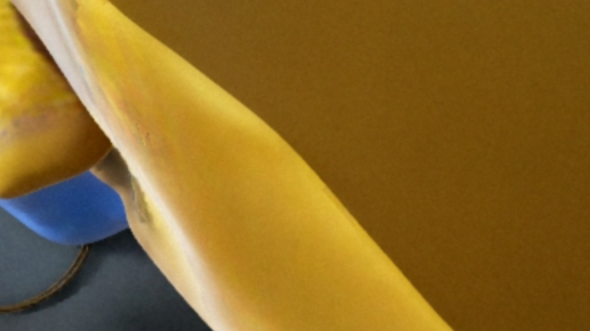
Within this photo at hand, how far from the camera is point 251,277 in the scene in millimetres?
125

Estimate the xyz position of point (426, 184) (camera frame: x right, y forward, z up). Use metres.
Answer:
(0.020, 0.116, -0.003)

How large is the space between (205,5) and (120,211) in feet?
0.893

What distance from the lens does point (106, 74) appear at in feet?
0.357

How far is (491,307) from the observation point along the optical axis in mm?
121

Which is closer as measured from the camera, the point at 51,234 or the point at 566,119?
the point at 566,119

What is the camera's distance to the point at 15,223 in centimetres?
45.6

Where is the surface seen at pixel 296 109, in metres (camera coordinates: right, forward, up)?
(0.000, 0.107, 0.008)

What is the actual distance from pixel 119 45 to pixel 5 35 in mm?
77

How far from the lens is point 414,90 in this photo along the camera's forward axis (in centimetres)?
11.6

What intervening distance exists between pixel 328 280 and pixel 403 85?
0.107 feet

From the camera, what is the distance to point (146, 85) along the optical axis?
0.106 metres

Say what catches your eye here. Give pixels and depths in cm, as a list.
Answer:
- coiled strands [16,307]: 44.7 cm

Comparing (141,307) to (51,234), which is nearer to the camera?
(51,234)

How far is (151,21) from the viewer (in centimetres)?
9.7

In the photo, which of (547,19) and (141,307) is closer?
(547,19)

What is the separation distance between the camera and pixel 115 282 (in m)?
0.463

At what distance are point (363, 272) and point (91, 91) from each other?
0.178 ft
